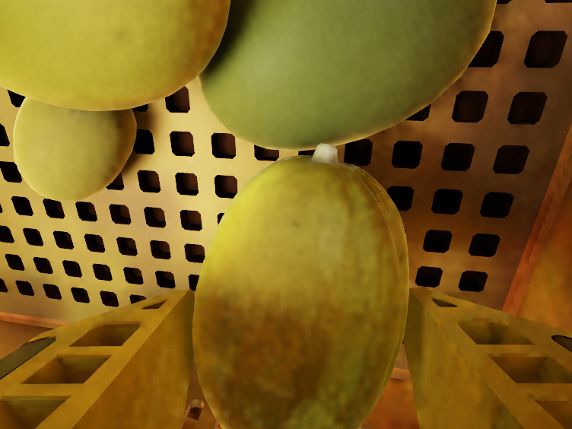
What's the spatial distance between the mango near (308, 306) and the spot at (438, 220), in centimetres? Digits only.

9.4

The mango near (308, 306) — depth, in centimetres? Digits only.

6.1

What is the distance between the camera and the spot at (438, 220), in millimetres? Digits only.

131

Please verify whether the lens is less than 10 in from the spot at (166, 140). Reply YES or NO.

YES

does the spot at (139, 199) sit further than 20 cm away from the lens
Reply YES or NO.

NO

